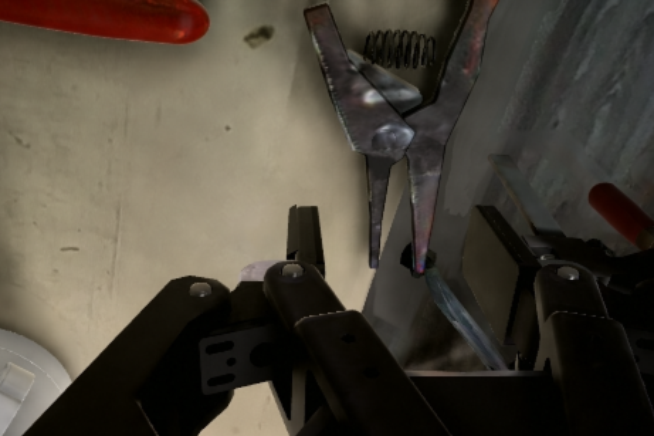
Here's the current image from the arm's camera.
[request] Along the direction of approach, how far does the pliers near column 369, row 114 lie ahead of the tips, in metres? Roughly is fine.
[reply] 0.03 metres.
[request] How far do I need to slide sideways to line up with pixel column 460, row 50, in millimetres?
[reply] 21 millimetres right, approximately.
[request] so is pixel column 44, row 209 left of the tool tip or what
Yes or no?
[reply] Yes.
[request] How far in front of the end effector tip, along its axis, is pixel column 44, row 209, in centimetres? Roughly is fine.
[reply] Estimated 4 centimetres.
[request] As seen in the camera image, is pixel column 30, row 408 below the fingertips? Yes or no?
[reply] Yes.
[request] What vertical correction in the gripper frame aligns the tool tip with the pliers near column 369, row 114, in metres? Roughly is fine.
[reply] Move the gripper 0.03 metres up.
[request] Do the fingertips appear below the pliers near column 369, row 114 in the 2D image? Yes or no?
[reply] Yes.
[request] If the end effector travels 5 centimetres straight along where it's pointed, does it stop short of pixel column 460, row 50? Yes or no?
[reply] No.
